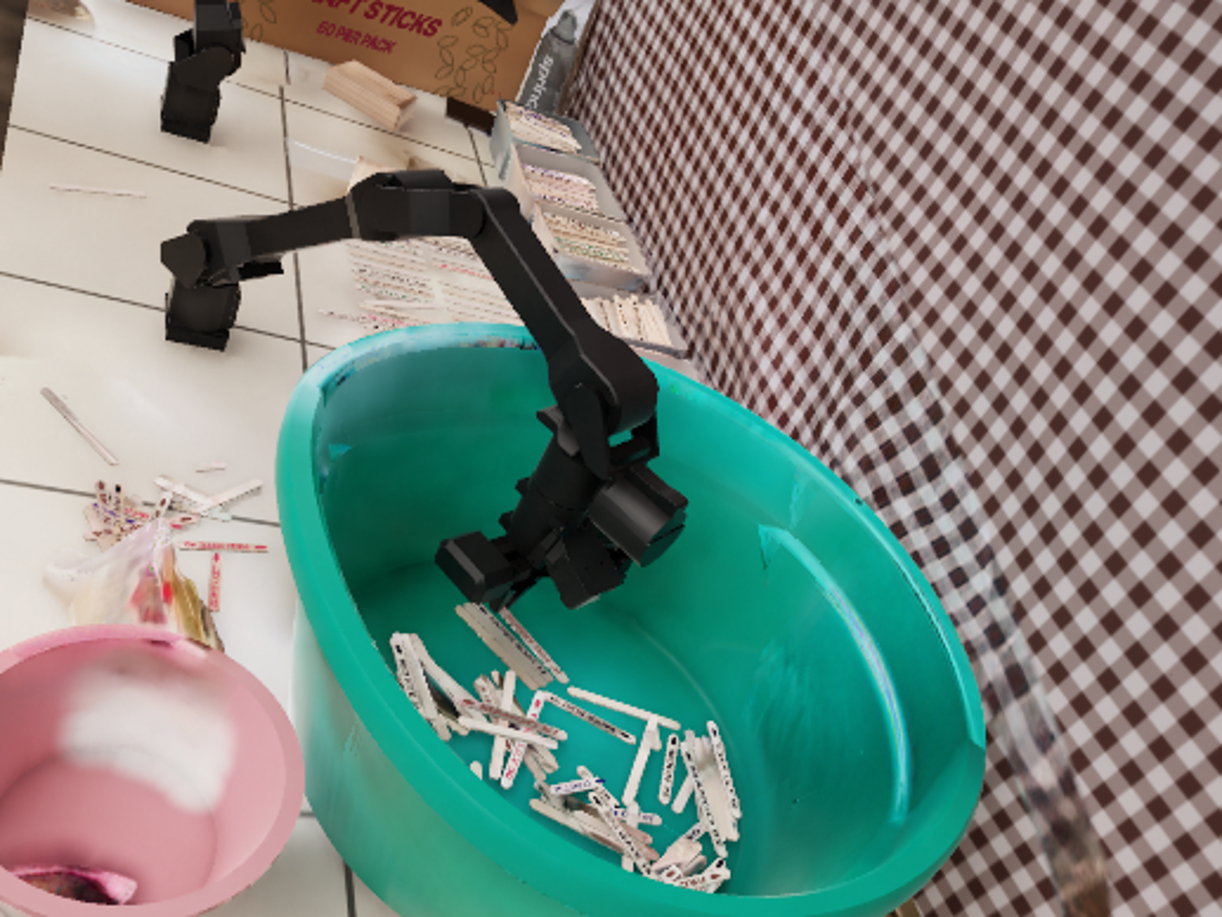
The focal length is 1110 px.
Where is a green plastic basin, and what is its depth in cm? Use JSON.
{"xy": [868, 807], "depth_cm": 89.6}
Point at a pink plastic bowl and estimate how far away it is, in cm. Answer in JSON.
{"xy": [169, 743], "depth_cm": 81.7}
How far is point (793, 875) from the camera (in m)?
0.91
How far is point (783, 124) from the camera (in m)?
1.32
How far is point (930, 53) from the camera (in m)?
1.11
